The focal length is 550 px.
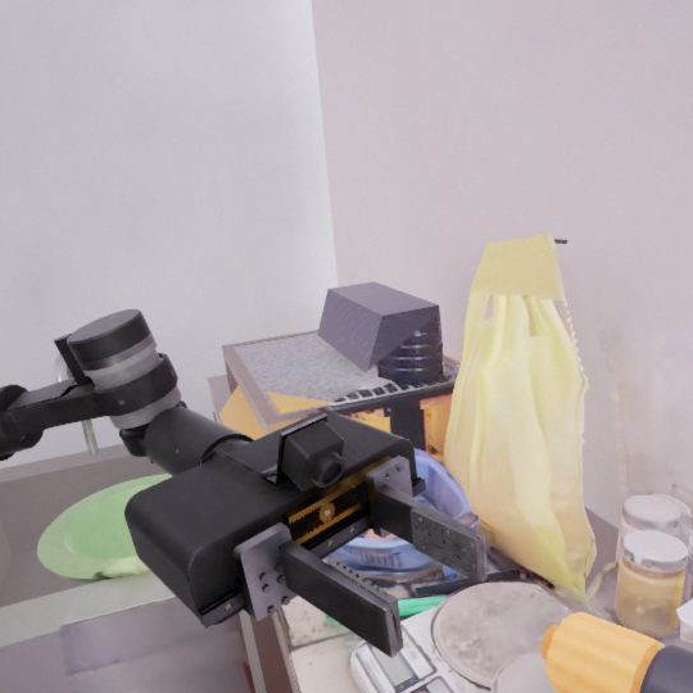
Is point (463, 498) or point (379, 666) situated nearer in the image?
point (379, 666)

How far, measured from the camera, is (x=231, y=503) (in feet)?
0.861

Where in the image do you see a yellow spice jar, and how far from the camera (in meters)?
[646,610], 0.513 meters

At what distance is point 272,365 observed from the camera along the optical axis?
100.8 cm

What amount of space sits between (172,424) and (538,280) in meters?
0.457

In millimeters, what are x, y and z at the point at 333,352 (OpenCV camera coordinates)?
(-26, 14, 1056)

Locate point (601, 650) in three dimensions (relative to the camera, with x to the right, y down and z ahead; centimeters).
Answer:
(7.3, 8.8, 15.2)

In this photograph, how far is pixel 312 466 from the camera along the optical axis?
0.250m

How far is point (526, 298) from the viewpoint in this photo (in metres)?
0.651

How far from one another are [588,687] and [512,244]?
0.606 meters

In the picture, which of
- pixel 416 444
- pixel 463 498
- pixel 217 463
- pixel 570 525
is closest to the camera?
pixel 217 463

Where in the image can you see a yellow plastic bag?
[535,394]

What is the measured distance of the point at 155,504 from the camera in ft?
0.886

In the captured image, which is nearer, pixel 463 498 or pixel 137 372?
pixel 137 372

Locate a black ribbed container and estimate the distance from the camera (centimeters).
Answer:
(411, 331), 82.9 centimeters

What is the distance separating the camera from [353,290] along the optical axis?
0.997m

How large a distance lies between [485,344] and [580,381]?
11.5cm

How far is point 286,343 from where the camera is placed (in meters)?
1.140

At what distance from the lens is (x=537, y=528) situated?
57.9cm

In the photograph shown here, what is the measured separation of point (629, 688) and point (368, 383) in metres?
0.741
